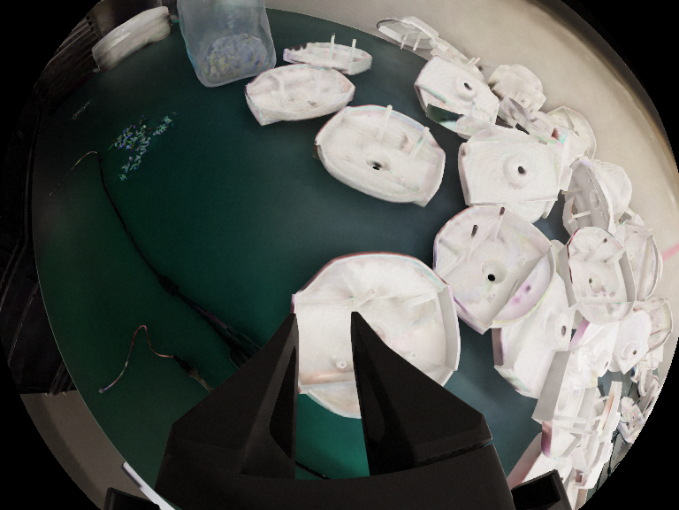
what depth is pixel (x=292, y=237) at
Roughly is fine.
About 19 cm from the camera.
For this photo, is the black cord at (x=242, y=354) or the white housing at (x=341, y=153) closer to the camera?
The black cord is nearer.
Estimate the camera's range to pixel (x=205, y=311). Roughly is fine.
Roughly 15 cm from the viewpoint.
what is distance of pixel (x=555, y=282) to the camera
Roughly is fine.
Estimated at 15 cm.
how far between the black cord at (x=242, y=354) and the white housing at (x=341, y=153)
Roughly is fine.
Approximately 18 cm.
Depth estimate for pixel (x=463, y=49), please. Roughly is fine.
That's 28 cm.
